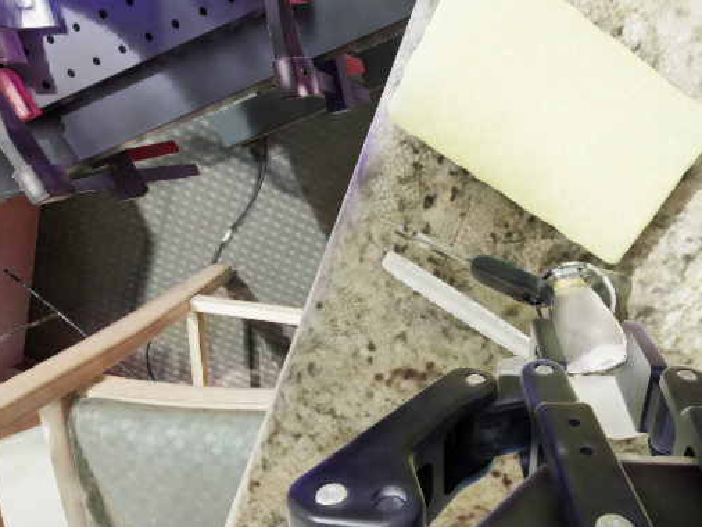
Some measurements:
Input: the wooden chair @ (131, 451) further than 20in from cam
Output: Yes.
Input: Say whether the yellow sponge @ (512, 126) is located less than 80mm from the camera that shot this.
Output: No.
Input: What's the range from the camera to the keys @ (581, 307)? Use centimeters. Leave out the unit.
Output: 14.7
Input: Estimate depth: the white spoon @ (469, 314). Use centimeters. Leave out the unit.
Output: 22.6
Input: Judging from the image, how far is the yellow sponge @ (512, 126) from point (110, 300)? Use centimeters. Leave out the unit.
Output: 148.2
